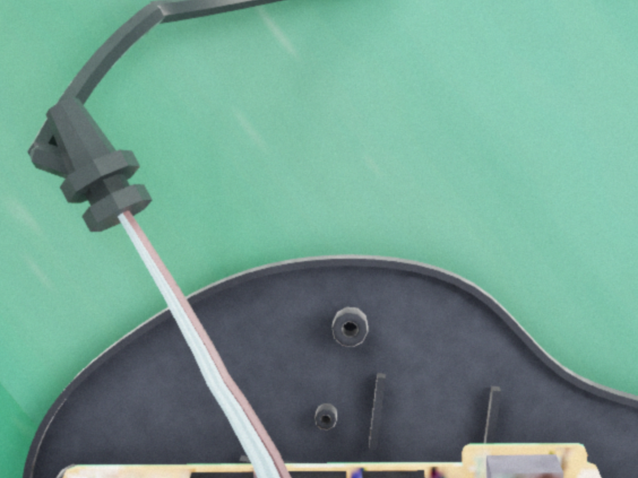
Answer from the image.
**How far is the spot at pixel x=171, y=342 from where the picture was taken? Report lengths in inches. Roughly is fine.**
8

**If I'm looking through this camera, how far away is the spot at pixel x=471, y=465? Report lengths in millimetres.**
166

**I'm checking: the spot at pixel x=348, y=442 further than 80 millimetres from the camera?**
yes

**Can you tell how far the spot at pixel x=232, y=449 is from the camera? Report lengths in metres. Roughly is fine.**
0.19

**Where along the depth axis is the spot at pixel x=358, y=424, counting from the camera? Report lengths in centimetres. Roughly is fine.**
19

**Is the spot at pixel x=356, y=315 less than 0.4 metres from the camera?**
yes

